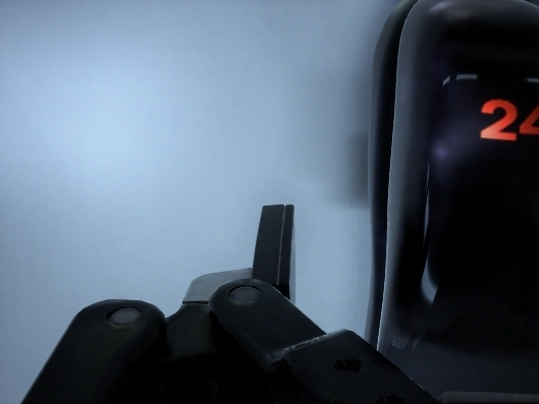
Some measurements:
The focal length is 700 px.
Q: how far are the fingertips from the point at x=145, y=171, in cm? Round it. Spell it out.
eight centimetres
What's the vertical misalignment between the gripper heading and the point at x=127, y=168, seen in the wrist cam, in cm? Round it. Spell it out.
up by one centimetre
Left or right of the claw is the point at x=205, y=184?
left
how much left or right till im lined up with the point at x=127, y=168
[cm] Round it. Spell it out.
left by eight centimetres
How far forward is the point at x=205, y=184, measured from the fingertips along where the gripper points, in cm? Round it. Spell it out.
two centimetres
Moving forward 1 centimetre along where it's aimed, does the hand stay short of the point at x=127, y=168? (Y/N)
Y
